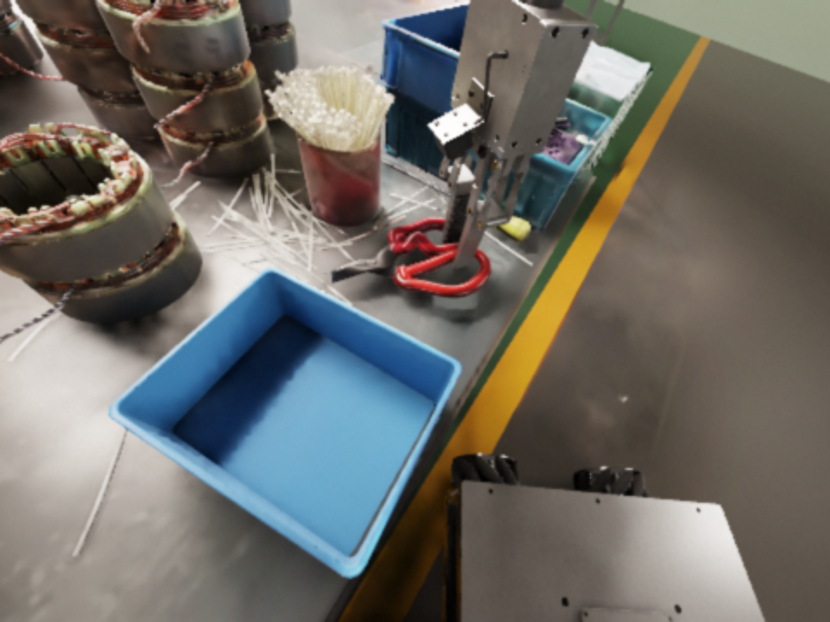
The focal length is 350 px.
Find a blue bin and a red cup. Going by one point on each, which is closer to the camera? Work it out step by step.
Blue bin: at (275, 444), depth: about 26.8 cm
Red cup: at (343, 197), depth: about 38.4 cm
Compare the depths: 26.8 < 38.4
Closer to the camera: blue bin
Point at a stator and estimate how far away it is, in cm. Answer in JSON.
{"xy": [232, 92], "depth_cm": 36.7}
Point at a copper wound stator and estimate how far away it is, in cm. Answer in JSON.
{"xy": [12, 170], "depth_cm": 25.6}
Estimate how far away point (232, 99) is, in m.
0.371
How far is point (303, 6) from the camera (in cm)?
82.6
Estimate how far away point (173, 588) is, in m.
0.215
